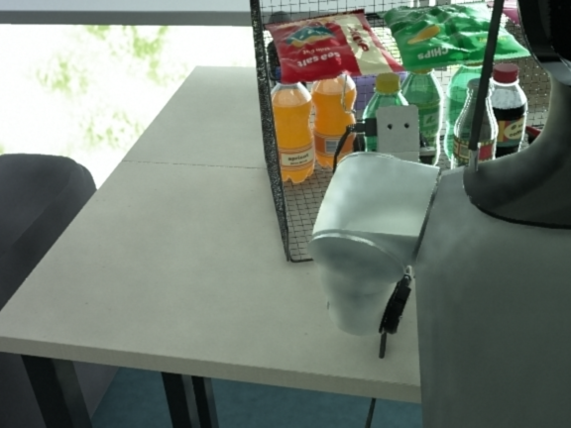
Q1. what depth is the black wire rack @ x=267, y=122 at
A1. 36.7 inches

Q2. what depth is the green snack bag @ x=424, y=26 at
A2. 35.0 inches

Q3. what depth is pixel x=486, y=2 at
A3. 39.1 inches

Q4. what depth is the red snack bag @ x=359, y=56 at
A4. 32.7 inches

